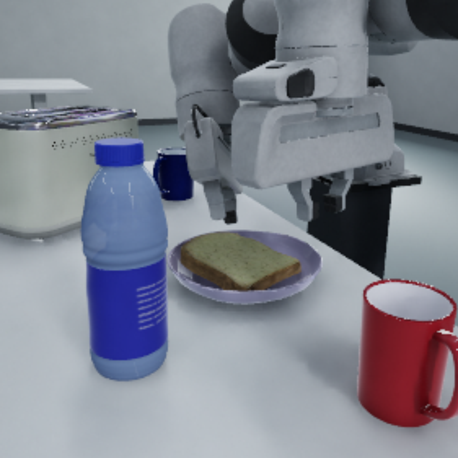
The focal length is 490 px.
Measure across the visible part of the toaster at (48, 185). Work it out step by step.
Actual size: about 22.8 cm
Edges: (42, 240), (57, 107)
Size in pixels = sqrt((57 - 42)^2 + (240 - 107)^2) = 134 px
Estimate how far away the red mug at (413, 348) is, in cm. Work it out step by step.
Actual size: about 11.6 cm
Edges: (413, 280), (413, 426)
Size in pixels = 426 - 280 = 146 px
Distance from the camera = focal length * actual size / size in pixels = 490 * 11.6 / 146 = 38.9 cm
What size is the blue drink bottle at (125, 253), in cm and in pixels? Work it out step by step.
Actual size: about 19.0 cm
Edges: (119, 166), (135, 379)
Size in pixels = sqrt((135 - 119)^2 + (379 - 166)^2) = 214 px
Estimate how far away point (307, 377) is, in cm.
44.6
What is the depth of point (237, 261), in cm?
61.9
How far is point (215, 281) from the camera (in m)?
0.59
